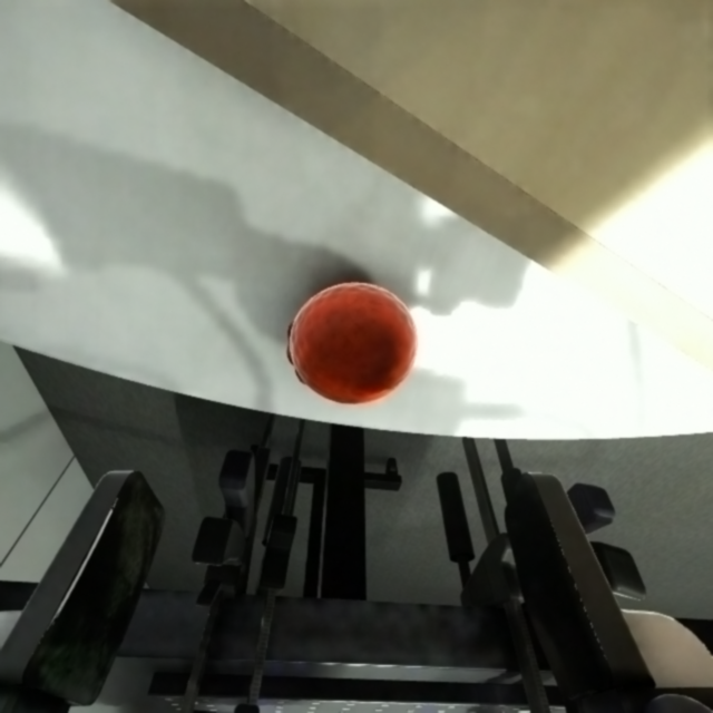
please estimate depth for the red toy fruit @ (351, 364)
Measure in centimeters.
11.1
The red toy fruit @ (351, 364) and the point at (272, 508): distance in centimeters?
29.7
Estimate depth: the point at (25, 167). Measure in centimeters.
11.6
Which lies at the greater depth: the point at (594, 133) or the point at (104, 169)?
point at (104, 169)
